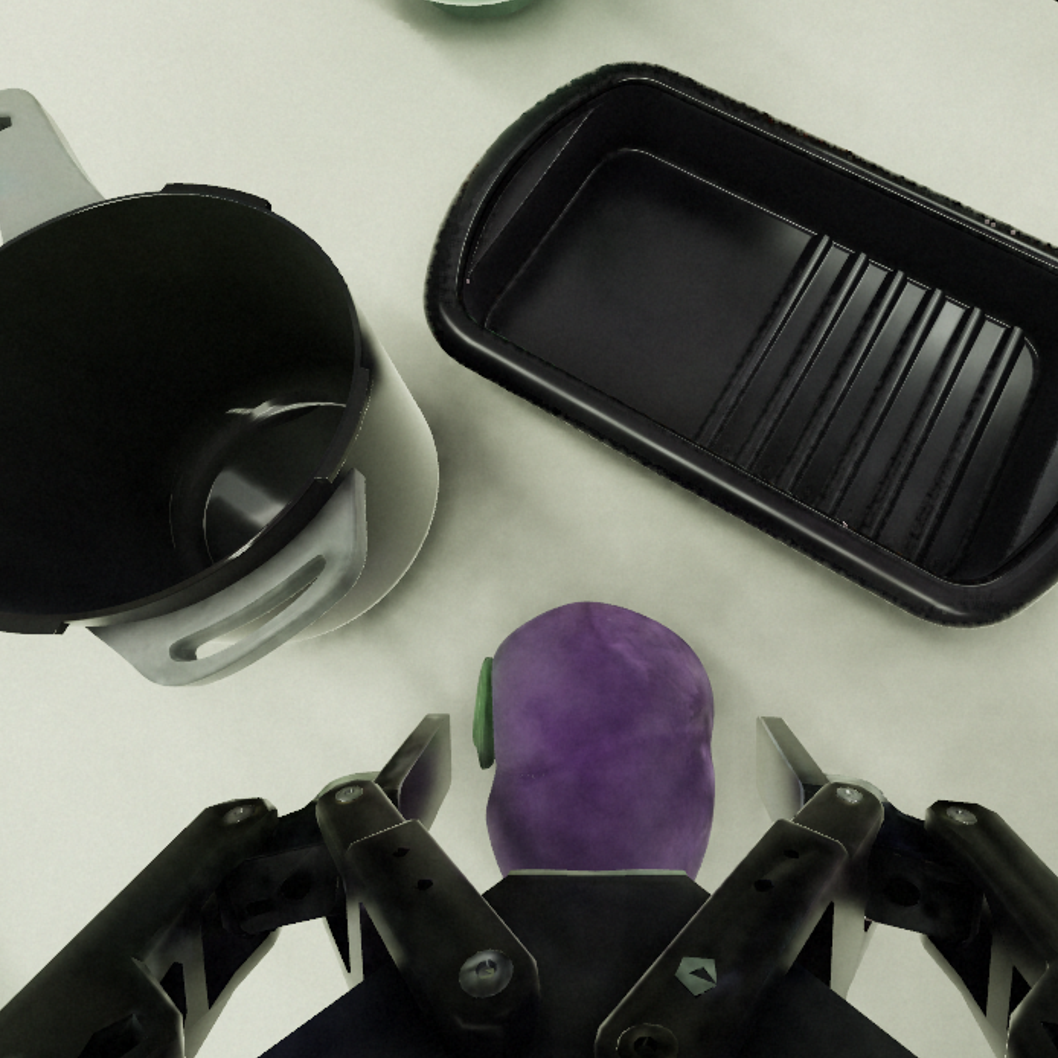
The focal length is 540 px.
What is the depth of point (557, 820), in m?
0.126
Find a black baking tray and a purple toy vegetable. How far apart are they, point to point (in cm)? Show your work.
Black baking tray: pixel (901, 348), depth ≈ 21.9 cm
Purple toy vegetable: pixel (596, 795), depth ≈ 12.7 cm
Gap in the image plane ≈ 18.3 cm
Depth gap = 21.9 - 12.7 = 9.2 cm
Distance = √(gap in the image plane² + depth gap²) = √(18.3² + 9.2²) = 20.5 cm
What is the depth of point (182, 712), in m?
0.190
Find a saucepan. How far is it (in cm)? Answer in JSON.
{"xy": [127, 473], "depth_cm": 18.7}
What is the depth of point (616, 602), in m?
0.200
